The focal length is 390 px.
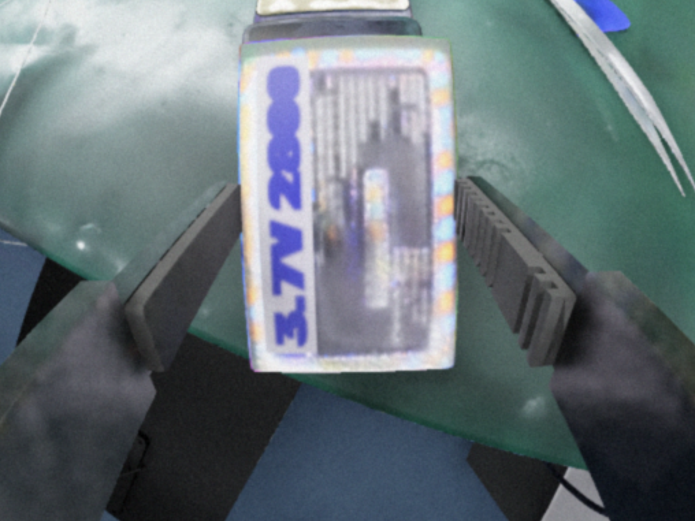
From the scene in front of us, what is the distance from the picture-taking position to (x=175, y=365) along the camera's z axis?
0.54 meters

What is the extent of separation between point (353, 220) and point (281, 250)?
0.02 m

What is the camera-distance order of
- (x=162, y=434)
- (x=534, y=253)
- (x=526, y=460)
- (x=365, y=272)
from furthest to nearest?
(x=526, y=460) > (x=162, y=434) > (x=365, y=272) > (x=534, y=253)

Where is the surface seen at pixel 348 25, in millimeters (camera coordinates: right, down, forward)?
(0, -76, 111)

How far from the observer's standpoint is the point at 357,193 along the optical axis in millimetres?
93

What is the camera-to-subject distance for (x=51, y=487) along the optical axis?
26 millimetres

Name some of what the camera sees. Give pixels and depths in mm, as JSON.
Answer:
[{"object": "silver tweezers", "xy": [588, 36], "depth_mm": 140}]

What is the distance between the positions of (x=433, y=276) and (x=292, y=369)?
0.143 feet

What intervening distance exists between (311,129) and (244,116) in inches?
0.68

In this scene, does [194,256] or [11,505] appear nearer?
[11,505]

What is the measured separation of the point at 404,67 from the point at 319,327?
0.07 m

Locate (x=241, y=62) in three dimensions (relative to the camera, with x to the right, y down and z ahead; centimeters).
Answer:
(-2.7, -5.0, 8.9)

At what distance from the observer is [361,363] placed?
9.9cm

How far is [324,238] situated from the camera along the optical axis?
95 mm

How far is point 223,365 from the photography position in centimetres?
54.1

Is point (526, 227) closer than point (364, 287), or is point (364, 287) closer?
point (526, 227)

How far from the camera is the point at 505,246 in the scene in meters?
0.06

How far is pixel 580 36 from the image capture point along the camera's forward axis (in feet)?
0.47
